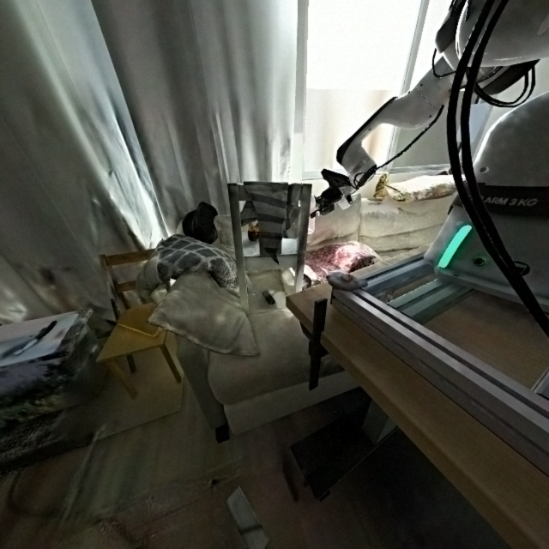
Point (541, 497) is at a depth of 14.2 cm.
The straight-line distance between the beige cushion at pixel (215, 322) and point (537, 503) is 59.4 cm.
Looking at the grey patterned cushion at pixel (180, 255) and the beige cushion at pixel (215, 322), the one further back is the grey patterned cushion.
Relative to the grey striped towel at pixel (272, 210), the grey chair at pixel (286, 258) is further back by 14.1 cm.
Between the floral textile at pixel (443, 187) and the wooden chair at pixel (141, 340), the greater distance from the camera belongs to the floral textile.
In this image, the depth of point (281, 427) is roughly 85.6 cm.
